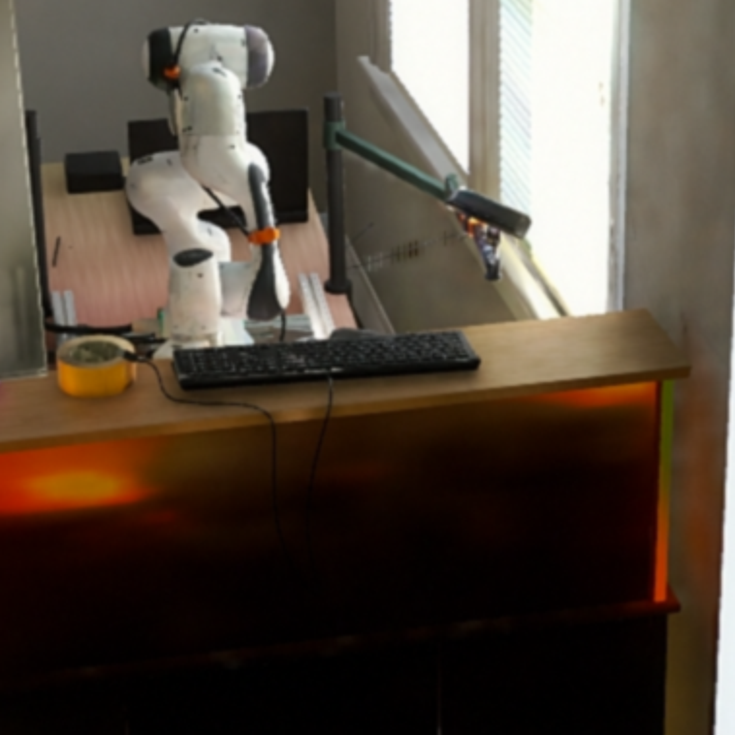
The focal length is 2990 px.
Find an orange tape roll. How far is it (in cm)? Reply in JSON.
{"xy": [99, 375], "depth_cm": 442.1}
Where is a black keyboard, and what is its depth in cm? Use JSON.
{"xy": [433, 355], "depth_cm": 446.7}
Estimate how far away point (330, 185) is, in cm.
568.7
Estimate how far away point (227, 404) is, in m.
4.38
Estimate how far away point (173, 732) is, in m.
4.65
